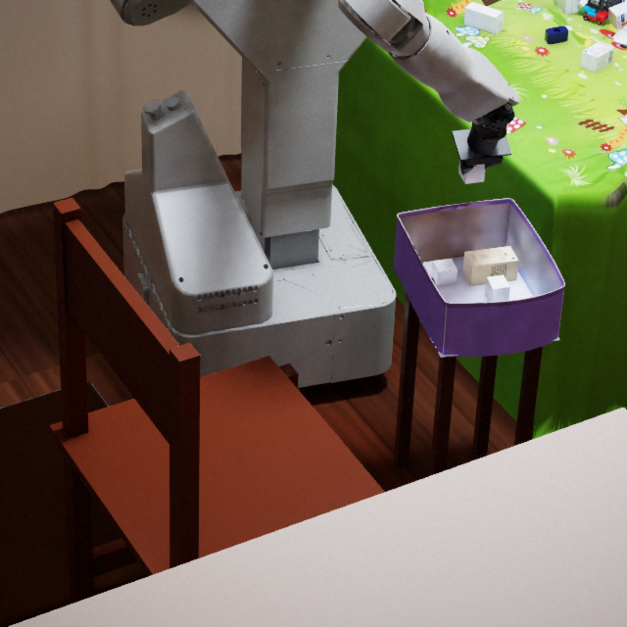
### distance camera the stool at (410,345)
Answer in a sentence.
It's roughly 434 centimetres from the lens.

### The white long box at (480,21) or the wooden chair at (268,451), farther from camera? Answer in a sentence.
That would be the white long box.

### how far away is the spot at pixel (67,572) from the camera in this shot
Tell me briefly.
Looks like 421 centimetres.

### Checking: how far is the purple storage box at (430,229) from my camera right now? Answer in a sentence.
The purple storage box at (430,229) sits about 425 centimetres away.

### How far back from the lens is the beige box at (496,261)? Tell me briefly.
421 centimetres or so.

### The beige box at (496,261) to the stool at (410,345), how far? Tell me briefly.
26 centimetres

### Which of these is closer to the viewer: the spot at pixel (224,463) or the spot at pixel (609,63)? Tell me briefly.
The spot at pixel (224,463), by the look of it.

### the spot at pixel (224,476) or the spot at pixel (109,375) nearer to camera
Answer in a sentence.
I'd say the spot at pixel (224,476).

